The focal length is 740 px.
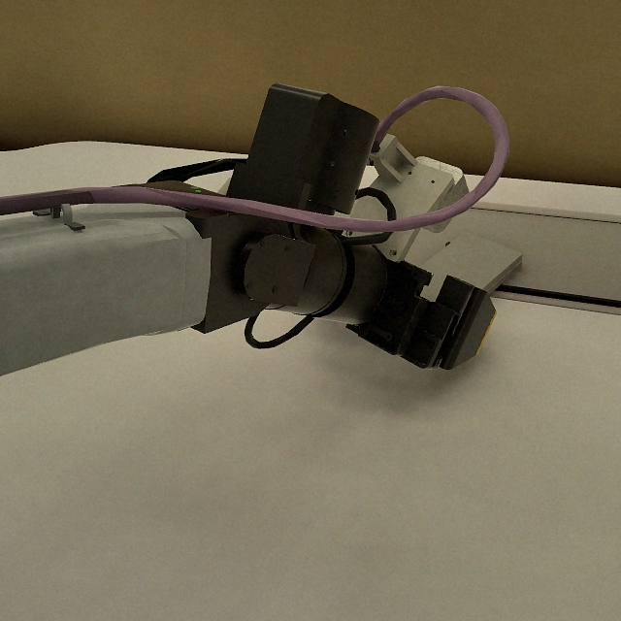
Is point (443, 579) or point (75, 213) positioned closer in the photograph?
point (75, 213)

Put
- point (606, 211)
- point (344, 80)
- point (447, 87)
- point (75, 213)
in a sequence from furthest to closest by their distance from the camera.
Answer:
point (344, 80)
point (606, 211)
point (447, 87)
point (75, 213)

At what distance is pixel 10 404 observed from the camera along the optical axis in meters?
0.573

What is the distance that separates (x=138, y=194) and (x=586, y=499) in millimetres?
322

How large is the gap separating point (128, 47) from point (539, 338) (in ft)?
1.863

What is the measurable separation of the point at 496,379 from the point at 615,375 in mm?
83

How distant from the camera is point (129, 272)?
0.310m

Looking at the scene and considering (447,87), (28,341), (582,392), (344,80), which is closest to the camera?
(28,341)

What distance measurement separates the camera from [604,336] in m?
0.552

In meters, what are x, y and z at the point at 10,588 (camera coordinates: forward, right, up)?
(0.451, -0.184, -0.170)

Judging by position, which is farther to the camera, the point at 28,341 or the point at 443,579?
the point at 443,579

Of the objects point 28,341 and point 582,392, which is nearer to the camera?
point 28,341

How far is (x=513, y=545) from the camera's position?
0.433m

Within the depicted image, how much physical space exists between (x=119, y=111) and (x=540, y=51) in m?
0.499

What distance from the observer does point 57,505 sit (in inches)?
19.47

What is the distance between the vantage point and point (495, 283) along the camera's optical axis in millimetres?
599

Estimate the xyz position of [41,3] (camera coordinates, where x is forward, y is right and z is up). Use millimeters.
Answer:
(840, -307, 350)

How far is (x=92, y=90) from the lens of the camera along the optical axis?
896 mm

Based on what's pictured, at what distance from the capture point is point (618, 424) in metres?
0.490

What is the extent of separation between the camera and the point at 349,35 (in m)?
0.729

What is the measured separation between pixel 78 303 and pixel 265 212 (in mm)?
99

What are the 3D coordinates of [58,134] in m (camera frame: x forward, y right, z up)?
(0.965, -0.330, 0.231)

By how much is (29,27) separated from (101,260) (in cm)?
69.7
